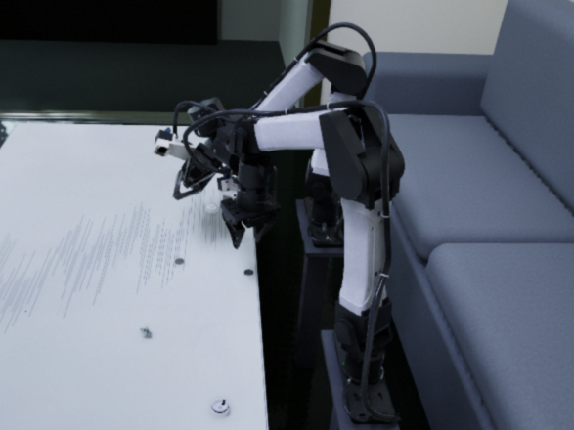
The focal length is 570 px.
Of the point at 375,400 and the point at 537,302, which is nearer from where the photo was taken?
the point at 375,400

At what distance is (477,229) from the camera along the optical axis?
147.8 centimetres

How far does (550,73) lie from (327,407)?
1.103m

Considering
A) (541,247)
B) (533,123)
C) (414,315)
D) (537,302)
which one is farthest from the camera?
(533,123)

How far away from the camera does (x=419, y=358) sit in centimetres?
149.0

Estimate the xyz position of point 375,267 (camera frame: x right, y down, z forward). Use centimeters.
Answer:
(13.4, 7.9, 86.6)

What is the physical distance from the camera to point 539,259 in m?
1.375

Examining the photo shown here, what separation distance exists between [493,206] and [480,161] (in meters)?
0.264

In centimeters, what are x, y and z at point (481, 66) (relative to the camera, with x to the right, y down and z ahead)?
(69.3, -52.9, 205.4)

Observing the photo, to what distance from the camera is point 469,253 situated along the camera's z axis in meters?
1.375

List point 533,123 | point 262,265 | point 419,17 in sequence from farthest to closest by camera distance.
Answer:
point 419,17
point 262,265
point 533,123

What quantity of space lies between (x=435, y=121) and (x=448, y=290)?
0.882 m

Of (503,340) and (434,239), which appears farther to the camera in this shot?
(434,239)

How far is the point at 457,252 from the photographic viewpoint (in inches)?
54.15

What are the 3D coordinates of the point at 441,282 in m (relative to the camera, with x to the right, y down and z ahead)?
(0.359, 0.158, 1.342)

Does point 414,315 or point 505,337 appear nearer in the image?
point 505,337

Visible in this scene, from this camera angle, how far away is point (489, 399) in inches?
43.37

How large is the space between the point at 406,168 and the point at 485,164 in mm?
256

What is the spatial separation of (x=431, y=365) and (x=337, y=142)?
826 millimetres

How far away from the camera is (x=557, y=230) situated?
4.924ft

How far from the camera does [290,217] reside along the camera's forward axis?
7.335ft

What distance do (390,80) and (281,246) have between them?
27.90 inches

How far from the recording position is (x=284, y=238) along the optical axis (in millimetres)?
2113
